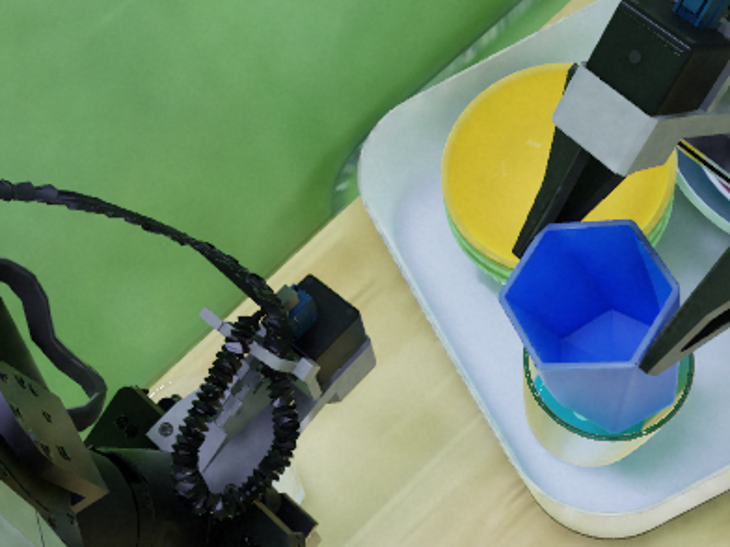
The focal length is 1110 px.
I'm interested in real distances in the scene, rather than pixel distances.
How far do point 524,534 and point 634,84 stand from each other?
0.308 m

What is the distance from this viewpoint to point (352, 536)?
23.38 inches

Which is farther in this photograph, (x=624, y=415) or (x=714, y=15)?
(x=624, y=415)

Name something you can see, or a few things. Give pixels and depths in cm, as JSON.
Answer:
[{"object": "blue hexagonal cup", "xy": [611, 302], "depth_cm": 50.8}]

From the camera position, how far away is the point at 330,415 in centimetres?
62.6

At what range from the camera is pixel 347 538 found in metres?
0.594

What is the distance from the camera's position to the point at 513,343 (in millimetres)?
620

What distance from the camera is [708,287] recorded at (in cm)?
40.1

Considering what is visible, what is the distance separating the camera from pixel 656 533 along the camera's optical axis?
1.855 ft

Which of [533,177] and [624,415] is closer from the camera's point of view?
[624,415]

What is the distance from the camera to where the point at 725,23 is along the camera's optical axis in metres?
0.345

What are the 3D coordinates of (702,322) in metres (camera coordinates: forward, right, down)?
(0.408, 0.122, 0.018)

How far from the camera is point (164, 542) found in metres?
0.390

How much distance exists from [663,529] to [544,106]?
9.12 inches

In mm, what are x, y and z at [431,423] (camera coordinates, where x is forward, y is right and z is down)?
(613, 36, 82)

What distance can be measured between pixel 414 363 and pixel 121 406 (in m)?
0.217

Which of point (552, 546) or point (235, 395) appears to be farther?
point (552, 546)

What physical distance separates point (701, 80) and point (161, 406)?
0.256 metres
